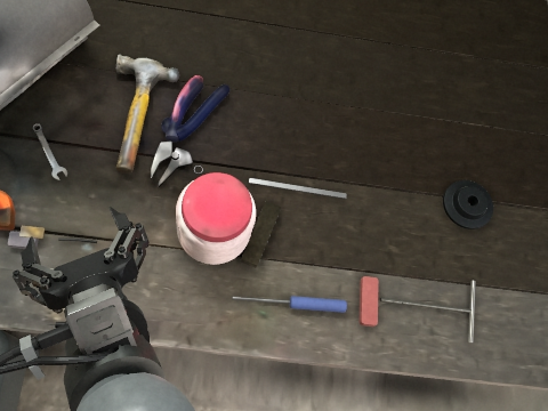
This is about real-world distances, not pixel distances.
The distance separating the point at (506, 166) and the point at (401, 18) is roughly 34.3 centimetres.
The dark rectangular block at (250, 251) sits 91.1 centimetres from the camera.
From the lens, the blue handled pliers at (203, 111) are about 98.1 centimetres away.
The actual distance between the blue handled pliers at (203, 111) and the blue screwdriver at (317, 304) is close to 36.7 centimetres.
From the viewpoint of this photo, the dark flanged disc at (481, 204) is 99.0 centimetres away.
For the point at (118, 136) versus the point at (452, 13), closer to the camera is the point at (118, 136).
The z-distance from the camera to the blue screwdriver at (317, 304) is 89.5 centimetres.
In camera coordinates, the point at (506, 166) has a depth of 105.0 centimetres.
